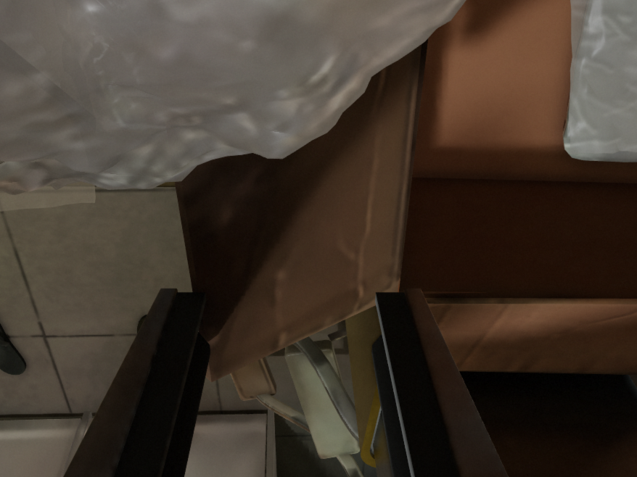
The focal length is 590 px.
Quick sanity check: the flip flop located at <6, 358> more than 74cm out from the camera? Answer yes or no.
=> Yes
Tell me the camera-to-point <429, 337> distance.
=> About 13.8cm
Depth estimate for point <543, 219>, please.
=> About 29.2cm
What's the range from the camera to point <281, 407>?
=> About 122.7cm
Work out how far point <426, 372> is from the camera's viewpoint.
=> About 12.9cm
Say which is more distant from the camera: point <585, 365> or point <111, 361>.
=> Point <111, 361>
